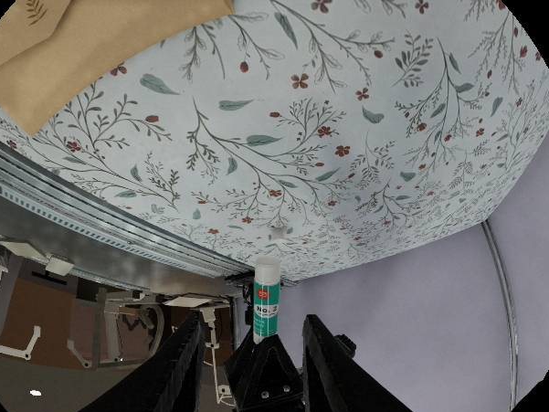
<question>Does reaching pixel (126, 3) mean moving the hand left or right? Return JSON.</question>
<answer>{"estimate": "left"}</answer>
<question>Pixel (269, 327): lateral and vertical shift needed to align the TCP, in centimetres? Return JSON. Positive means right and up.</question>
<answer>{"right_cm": 1.0, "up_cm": -6.2}</answer>
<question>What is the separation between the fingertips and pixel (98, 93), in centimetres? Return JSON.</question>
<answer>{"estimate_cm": 19.1}</answer>
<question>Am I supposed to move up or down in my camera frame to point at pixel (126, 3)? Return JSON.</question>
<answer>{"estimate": "up"}</answer>
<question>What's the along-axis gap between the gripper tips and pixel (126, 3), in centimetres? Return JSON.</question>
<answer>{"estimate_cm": 5.8}</answer>
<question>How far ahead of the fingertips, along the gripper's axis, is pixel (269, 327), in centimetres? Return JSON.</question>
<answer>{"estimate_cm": 4.3}</answer>
